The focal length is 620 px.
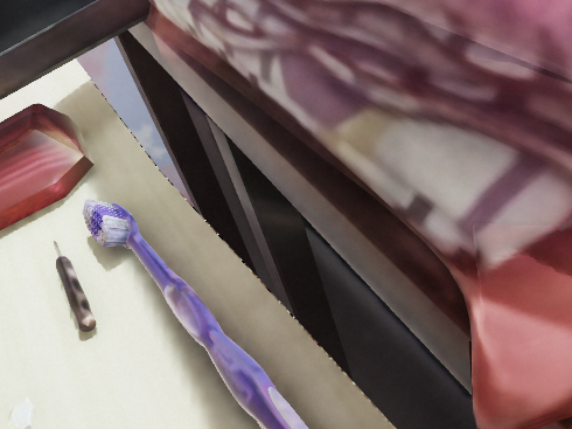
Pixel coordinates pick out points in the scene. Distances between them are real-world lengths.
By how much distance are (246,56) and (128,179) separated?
110 millimetres

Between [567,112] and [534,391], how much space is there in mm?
58

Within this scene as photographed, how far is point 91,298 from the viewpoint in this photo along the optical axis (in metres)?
0.258

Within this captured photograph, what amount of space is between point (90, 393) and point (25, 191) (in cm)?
13.2

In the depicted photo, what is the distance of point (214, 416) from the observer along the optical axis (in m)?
0.201

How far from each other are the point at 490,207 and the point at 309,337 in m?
0.087

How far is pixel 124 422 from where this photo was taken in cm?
20.8

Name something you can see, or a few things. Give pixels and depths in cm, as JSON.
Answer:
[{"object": "red box", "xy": [13, 154], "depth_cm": 31.0}, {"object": "small dark screwdriver", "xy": [74, 293], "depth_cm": 25.1}, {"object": "purple toothbrush", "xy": [106, 223], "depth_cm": 26.3}]

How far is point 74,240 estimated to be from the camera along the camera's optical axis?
0.957 ft

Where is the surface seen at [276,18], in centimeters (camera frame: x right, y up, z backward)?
(-0.4, 6.4, -21.6)

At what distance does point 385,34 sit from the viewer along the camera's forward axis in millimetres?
179

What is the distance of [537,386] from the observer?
0.417 feet

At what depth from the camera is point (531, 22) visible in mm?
134

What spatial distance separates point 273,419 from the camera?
0.182 m

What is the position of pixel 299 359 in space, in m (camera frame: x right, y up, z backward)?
(0.004, -0.050, -0.210)
